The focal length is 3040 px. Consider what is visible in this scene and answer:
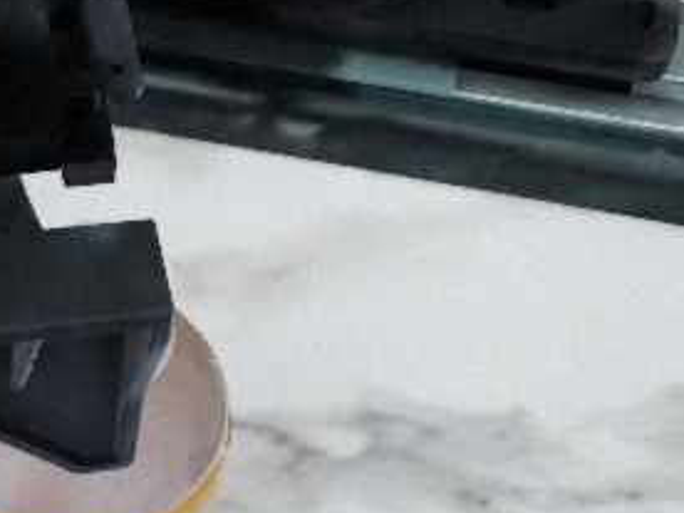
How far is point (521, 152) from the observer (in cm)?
89.5

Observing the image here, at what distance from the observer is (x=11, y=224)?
713mm

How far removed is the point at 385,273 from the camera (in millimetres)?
849

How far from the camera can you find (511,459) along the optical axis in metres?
0.82

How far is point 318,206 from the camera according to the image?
85.9 cm

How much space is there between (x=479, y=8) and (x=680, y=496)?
0.524 feet

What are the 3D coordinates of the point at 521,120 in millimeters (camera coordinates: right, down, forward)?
(53, -40, 893)

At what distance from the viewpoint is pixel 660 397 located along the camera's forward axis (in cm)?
83.7

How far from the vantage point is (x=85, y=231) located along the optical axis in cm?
53.0

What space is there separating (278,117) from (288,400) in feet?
0.34

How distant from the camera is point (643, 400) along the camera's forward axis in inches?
32.92

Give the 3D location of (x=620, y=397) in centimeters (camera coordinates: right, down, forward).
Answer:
(7.7, 3.9, 83.6)

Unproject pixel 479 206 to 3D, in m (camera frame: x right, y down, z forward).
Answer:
(0.039, -0.014, 0.865)

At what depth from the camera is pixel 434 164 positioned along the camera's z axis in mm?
889
